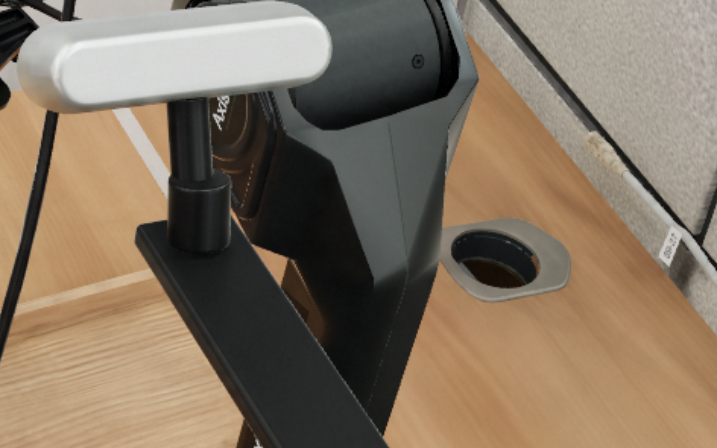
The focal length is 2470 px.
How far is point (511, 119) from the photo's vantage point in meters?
1.624

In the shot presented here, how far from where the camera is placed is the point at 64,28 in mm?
681

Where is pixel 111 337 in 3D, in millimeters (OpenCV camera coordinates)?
(-137, 63, 1370)

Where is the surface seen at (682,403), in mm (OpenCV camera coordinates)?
(186, 103, 1435)

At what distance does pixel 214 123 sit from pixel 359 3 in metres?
0.068

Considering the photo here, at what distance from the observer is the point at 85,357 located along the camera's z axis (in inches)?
53.30

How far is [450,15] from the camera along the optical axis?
90.7 centimetres

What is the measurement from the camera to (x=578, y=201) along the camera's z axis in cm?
156.7

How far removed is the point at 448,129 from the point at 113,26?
9.54 inches

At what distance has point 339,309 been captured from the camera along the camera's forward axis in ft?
2.973

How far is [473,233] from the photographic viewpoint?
152.3 cm

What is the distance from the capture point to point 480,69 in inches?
65.46

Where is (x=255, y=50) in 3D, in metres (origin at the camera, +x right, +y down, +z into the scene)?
(-0.029, -0.049, 0.694)

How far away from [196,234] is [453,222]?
0.837m

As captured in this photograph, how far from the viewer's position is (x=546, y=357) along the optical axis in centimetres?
144.4
